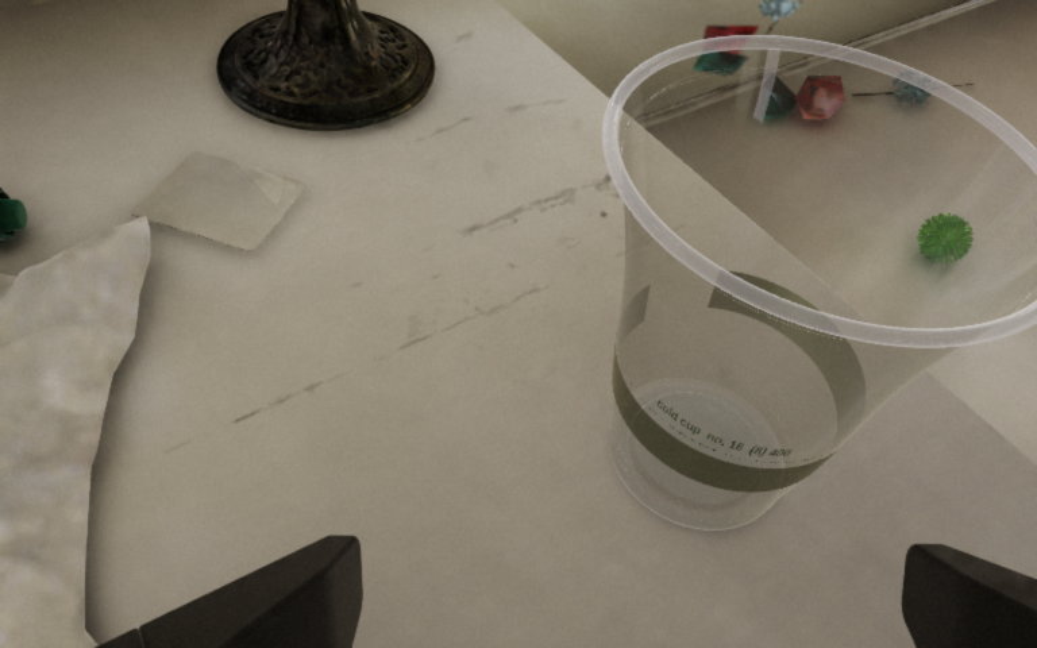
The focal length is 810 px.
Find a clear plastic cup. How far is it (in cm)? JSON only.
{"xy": [851, 242], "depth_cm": 20.9}
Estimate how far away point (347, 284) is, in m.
0.274
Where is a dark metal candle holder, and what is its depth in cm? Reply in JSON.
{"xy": [308, 34], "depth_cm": 32.8}
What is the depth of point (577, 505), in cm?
22.7
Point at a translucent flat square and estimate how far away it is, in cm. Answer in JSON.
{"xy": [261, 199], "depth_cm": 29.4}
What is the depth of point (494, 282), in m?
0.281
